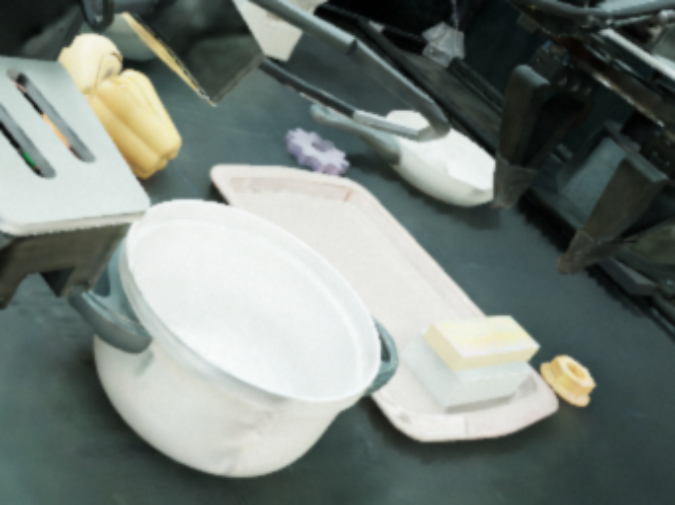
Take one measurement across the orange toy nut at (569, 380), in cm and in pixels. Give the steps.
Physical span ≈ 3.3 cm
Endpoints: (550, 361), (589, 400)
Apparent span = sqrt((589 - 550)^2 + (400 - 361)^2) = 55 px
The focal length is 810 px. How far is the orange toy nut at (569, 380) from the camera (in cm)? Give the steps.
Depth = focal length * physical span / apparent span = 810 * 3.3 / 55 = 48.6 cm
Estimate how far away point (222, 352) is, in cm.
37.6
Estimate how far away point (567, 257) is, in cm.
41.1
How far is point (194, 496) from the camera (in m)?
0.30
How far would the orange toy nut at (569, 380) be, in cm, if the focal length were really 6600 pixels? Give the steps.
Depth = focal length * physical span / apparent span = 6600 * 3.3 / 55 = 396.0 cm
